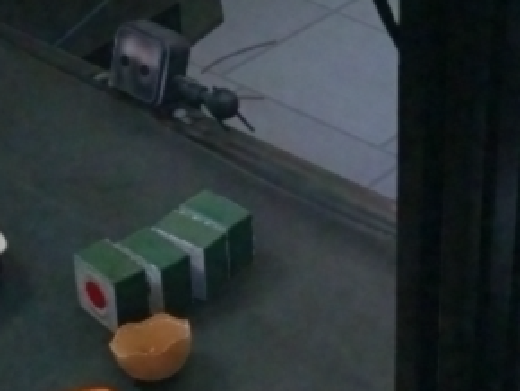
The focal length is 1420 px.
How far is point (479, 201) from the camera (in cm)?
33.4
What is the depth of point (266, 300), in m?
0.802
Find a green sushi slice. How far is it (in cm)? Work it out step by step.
Location: (153, 255)
Endpoints: (141, 227), (184, 310)
Size in pixels = √((184 − 141)² + (310 − 227)²) = 93 px
Real size ≈ 5.1 cm
Depth = focal length × real size / size in pixels = 1420 × 5.1 / 93 = 77.9 cm
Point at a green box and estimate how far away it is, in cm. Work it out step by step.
Location: (242, 251)
Endpoints: (200, 192), (252, 261)
Size in pixels = √((252 − 200)² + (261 − 192)²) = 86 px
Real size ≈ 5.0 cm
Depth = focal length × real size / size in pixels = 1420 × 5.0 / 86 = 82.6 cm
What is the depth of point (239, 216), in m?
0.801
